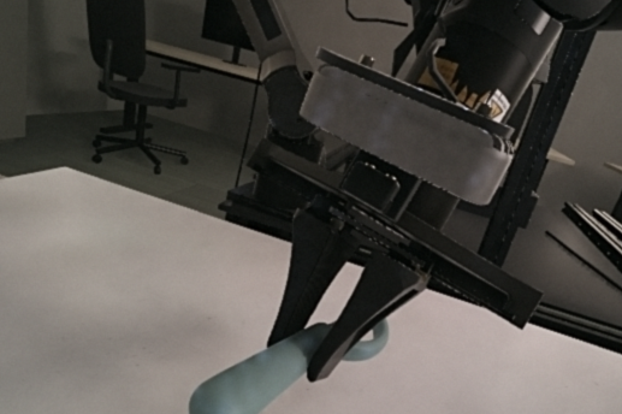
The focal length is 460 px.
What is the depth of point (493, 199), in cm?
91.9
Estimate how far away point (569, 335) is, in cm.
56.3
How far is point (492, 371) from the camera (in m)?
0.379
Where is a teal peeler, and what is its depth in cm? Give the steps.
Location: (255, 376)
Endpoints: (250, 356), (281, 393)
Apparent span = √((281 - 250)² + (393 - 356)²) = 48 px
Physical span ≈ 2.1 cm
Depth = focal length × physical span / apparent span = 460 × 2.1 / 48 = 20.1 cm
